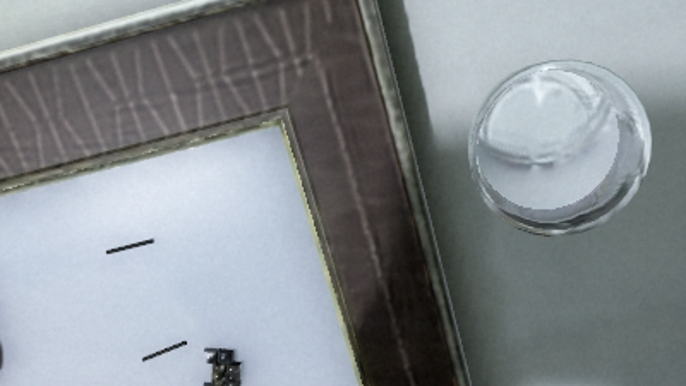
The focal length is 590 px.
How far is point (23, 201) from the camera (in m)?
0.14
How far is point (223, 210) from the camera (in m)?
0.14
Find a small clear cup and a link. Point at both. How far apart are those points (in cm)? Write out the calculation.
Small clear cup: pixel (594, 158), depth ≈ 13.5 cm
Link: pixel (228, 374), depth ≈ 14.8 cm
Difference across the image ≈ 10.3 cm
Depth difference = 14.8 − 13.5 = 1.3 cm
Distance = √(difference across the image² + depth difference²) = √(10.3² + 1.3²) = 10.4 cm
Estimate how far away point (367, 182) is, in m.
0.13
